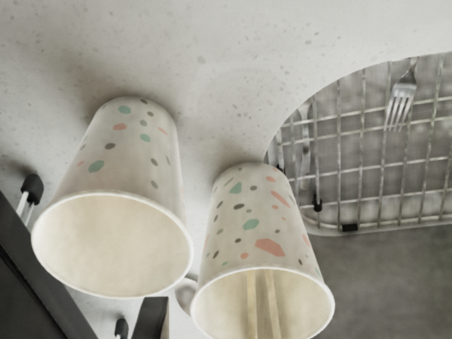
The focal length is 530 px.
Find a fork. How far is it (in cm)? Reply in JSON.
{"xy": [404, 83], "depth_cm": 58.2}
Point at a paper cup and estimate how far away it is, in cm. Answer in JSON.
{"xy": [135, 237], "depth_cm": 35.0}
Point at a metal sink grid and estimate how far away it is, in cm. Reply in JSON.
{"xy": [280, 166], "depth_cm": 66.3}
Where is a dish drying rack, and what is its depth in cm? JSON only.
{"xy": [57, 301], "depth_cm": 38.4}
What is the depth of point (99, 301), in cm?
51.1
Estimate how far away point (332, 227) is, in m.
0.739
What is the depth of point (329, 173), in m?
0.672
